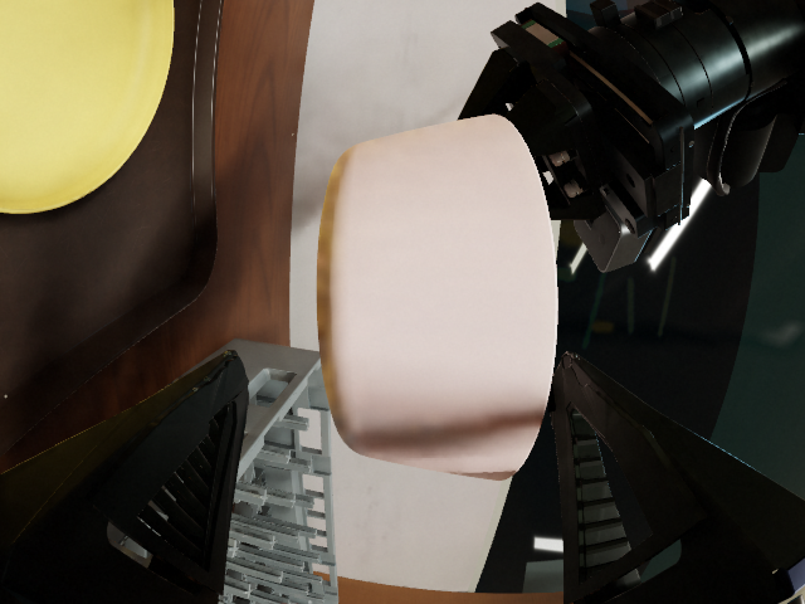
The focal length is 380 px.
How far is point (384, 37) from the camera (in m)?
0.428
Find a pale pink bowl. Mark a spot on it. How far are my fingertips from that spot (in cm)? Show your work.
Where the fingertips would meet: pixel (396, 378), depth ≈ 9.5 cm
Pale pink bowl: pixel (472, 312), depth ≈ 7.0 cm
Forward = object depth - fingertip depth = 7.0 - 9.5 = -2.5 cm
Right of the fingertips ≈ 1.5 cm
Down from the fingertips ≈ -1.7 cm
Distance = √(forward² + right² + down²) = √((-2.5)² + 1.5² + (-1.7)²) = 3.4 cm
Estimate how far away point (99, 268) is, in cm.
17.6
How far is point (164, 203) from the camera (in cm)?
23.0
